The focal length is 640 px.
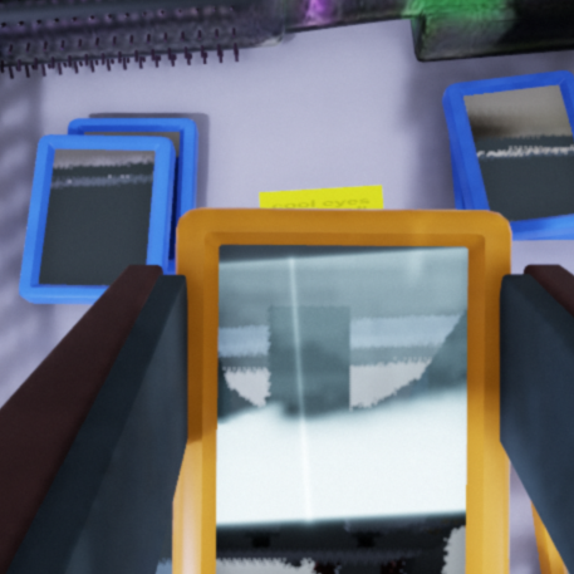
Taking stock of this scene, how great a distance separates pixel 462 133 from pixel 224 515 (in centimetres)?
15.3

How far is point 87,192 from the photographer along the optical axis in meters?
0.193

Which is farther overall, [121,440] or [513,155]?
[513,155]

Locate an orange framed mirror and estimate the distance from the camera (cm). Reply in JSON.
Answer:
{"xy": [324, 534], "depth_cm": 7.8}

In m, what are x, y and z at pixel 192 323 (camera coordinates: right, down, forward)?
(-0.011, 0.004, 0.077)

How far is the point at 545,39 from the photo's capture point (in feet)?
0.702

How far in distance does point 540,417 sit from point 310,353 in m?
0.027

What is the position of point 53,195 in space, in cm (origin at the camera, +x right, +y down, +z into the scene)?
(-7.0, -2.8, 19.2)

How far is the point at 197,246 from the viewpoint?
0.078m

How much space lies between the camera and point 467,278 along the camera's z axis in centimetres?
7.9

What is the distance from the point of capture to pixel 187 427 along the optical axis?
7.7 cm

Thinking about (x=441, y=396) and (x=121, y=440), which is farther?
(x=441, y=396)

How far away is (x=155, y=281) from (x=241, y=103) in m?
0.156

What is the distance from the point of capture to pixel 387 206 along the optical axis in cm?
20.6

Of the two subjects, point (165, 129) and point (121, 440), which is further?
point (165, 129)

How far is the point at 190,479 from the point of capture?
0.077 m

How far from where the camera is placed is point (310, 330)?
7.9 cm

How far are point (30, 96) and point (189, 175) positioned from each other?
0.216 feet

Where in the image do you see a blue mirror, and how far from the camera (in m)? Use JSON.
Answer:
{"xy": [112, 202], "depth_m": 0.192}
